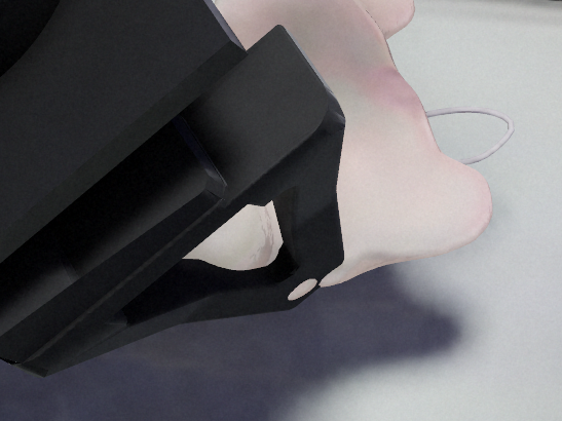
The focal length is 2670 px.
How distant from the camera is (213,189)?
413 millimetres

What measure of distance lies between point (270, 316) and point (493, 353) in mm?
45

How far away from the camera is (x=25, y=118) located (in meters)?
0.40

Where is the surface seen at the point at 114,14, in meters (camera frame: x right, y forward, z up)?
(-0.025, 0.402, 0.029)

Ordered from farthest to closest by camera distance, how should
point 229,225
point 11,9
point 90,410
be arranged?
1. point 90,410
2. point 229,225
3. point 11,9

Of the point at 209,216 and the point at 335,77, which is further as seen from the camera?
the point at 335,77

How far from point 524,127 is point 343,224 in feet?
0.31

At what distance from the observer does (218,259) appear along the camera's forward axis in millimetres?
467

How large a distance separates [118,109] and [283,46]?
37mm

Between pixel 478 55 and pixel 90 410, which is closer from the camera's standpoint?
pixel 90 410

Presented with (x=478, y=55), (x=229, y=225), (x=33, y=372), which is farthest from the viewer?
(x=478, y=55)

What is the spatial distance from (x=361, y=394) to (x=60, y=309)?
0.12m

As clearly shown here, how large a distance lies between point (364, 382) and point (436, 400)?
0.01 meters

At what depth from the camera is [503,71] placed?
576 millimetres

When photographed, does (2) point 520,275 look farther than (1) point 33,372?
Yes

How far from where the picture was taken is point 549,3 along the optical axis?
1.930ft

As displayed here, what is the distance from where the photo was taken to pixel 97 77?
1.310 ft

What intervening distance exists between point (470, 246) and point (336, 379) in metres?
0.04

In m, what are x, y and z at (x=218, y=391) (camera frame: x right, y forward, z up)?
(-0.012, 0.523, -0.036)

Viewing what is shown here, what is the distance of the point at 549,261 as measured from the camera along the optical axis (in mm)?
545

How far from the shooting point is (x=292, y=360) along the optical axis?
0.53 metres

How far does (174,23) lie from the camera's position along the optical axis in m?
0.40

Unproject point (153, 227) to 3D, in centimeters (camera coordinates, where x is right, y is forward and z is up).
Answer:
(-2.0, 41.2, -0.3)
